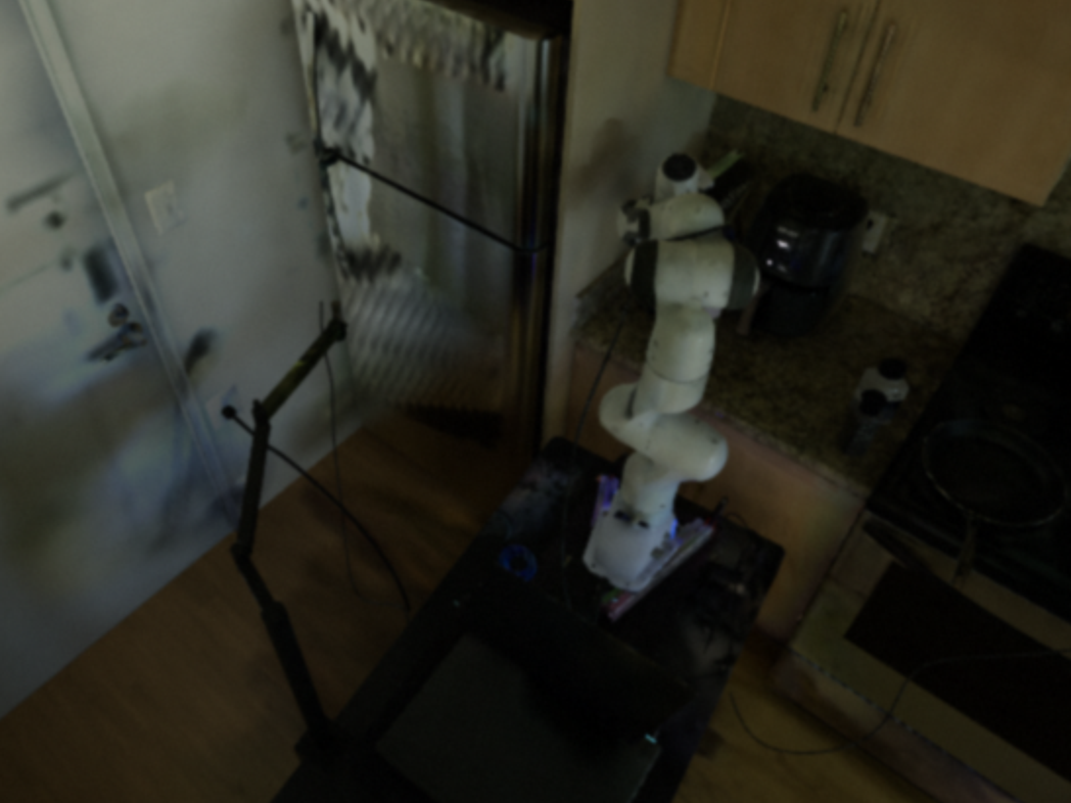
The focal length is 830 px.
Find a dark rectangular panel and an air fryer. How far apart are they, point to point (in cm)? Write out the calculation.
Dark rectangular panel: at (553, 725), depth ~ 146.7 cm
Air fryer: at (809, 265), depth ~ 200.4 cm
Offset across the image ~ 109.7 cm
Depth offset = 200.4 - 146.7 = 53.7 cm
Distance = sqrt(offset across the image**2 + depth offset**2) = sqrt(109.7**2 + 53.7**2) = 122.1 cm
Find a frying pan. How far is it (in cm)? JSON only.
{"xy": [970, 461], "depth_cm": 179.7}
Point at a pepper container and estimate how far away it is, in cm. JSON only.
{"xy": [858, 443], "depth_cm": 185.7}
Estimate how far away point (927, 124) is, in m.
1.615
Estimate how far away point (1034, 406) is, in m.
1.913
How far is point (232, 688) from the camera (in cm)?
244.7
